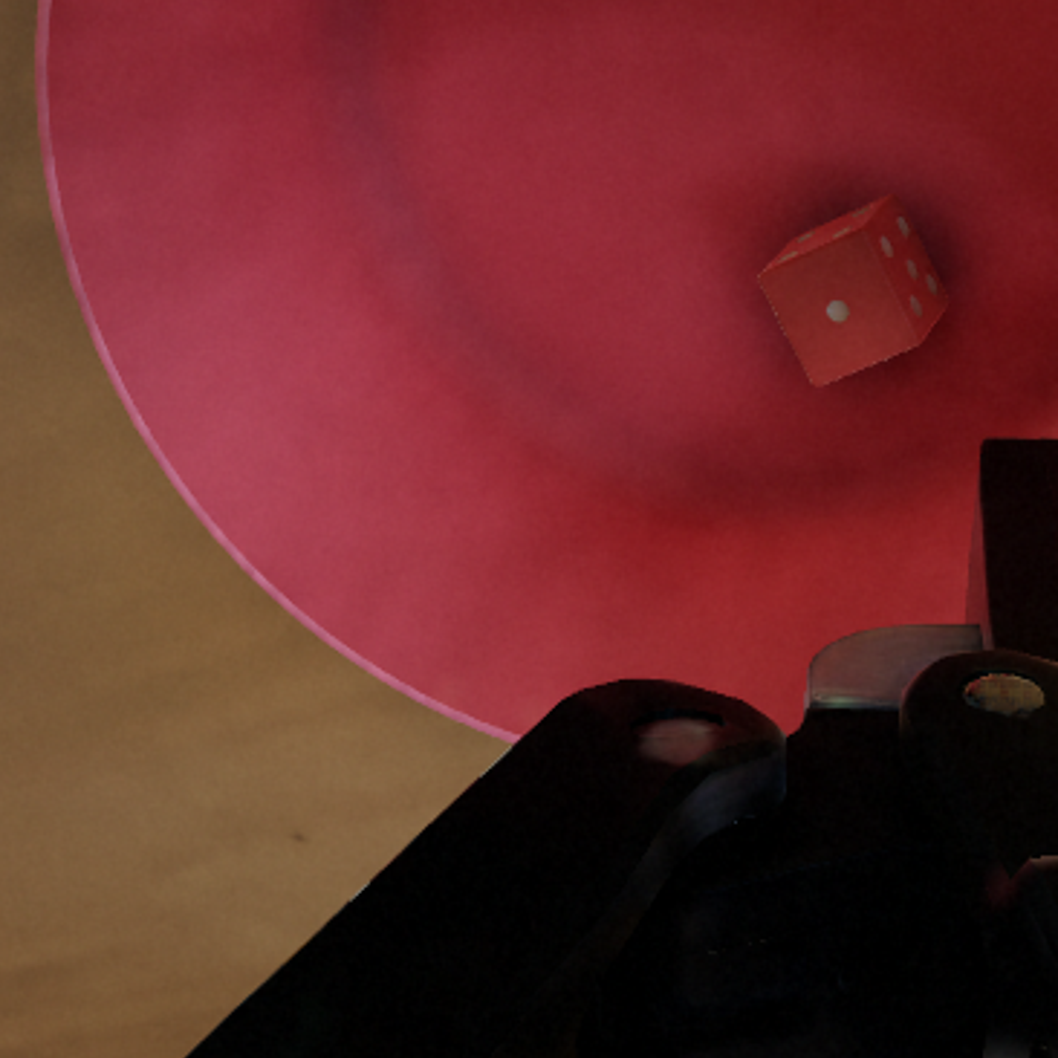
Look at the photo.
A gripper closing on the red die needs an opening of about 19 millimetres.
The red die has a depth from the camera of 233 millimetres.
